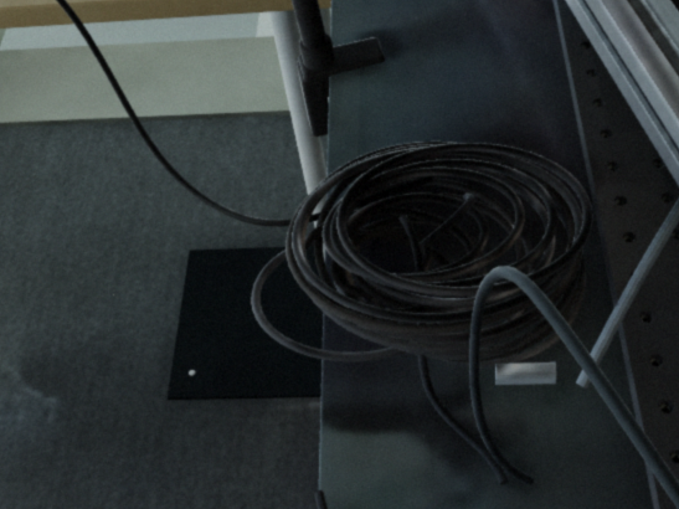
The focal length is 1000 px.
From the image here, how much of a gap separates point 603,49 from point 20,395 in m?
1.162

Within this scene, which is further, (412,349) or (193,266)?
(193,266)

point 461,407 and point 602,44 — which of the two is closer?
point 461,407

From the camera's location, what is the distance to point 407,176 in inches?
21.69

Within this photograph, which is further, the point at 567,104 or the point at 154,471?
the point at 154,471

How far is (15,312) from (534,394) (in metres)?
1.266

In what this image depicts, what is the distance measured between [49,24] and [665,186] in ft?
2.110

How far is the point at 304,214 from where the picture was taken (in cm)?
54.4

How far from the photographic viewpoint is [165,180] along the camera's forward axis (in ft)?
5.713

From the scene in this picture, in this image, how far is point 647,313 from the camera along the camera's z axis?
0.509m

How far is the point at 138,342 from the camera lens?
1.549m

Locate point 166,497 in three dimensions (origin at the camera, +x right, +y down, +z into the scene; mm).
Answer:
(-238, 334, 1391)

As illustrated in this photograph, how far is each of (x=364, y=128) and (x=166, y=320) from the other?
1.001 metres

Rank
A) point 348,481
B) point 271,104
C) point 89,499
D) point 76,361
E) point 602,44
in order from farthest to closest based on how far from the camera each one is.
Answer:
point 271,104
point 76,361
point 89,499
point 602,44
point 348,481

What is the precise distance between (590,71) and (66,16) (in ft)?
1.800

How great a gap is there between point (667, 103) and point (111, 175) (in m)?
1.355

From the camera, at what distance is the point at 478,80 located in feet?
2.092

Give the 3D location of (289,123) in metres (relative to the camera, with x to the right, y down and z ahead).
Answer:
(-0.089, -0.234, 1.789)

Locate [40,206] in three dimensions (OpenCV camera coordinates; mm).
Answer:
(-518, -83, 1738)

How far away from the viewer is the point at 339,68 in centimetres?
65.4

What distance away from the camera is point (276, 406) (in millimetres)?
1455

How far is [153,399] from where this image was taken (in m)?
1.486

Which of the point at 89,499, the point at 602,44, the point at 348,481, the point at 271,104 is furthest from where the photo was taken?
the point at 271,104
